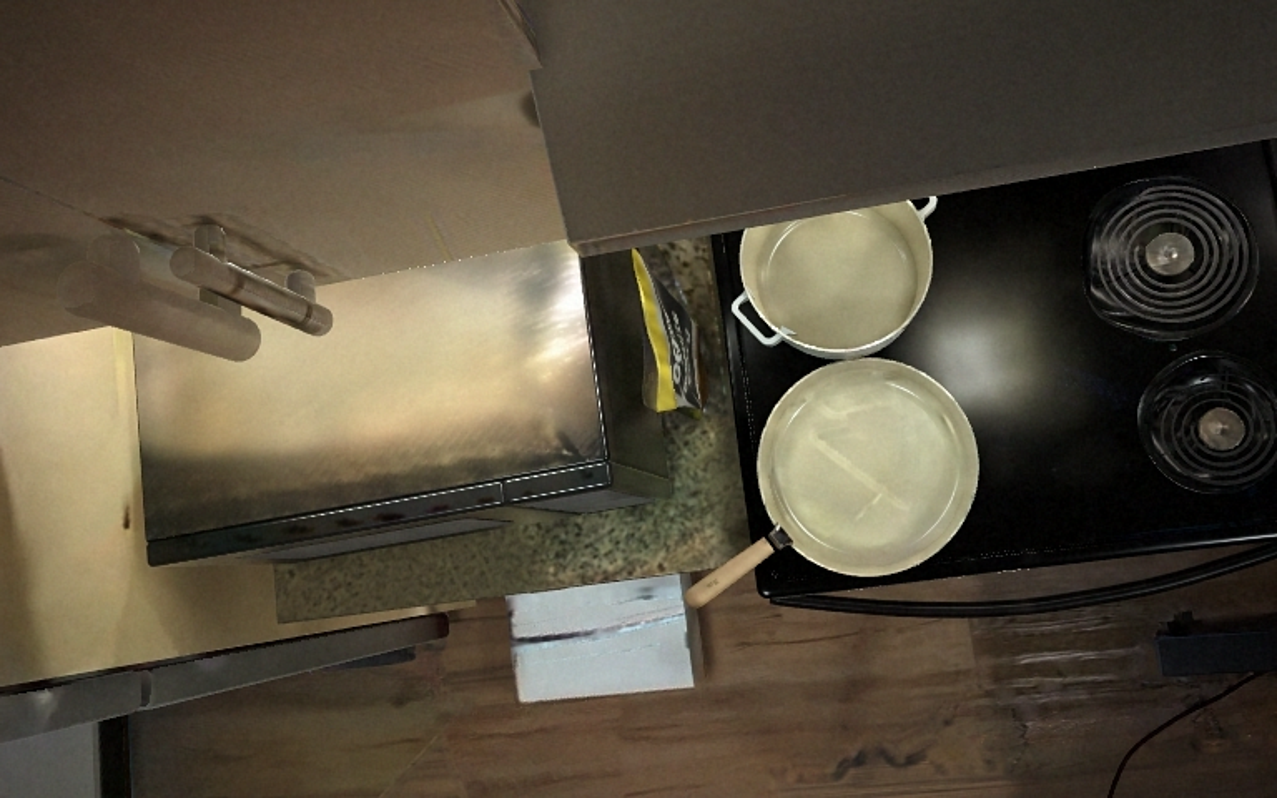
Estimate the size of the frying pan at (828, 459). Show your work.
Physical size ≈ 28.9 cm
Edges: (756, 467), (979, 467)
Size in pixels = 979 − 756 = 223 px
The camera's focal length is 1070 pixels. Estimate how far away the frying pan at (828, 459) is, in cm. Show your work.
Distance = focal length × physical size ÷ size in pixels = 1070 × 28.9 ÷ 223 = 138.7 cm
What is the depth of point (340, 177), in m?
0.82
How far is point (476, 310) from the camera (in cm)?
130.8
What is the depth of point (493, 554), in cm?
162.0
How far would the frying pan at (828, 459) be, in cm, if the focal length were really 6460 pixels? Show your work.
Distance = focal length × physical size ÷ size in pixels = 6460 × 28.9 ÷ 223 = 837.2 cm
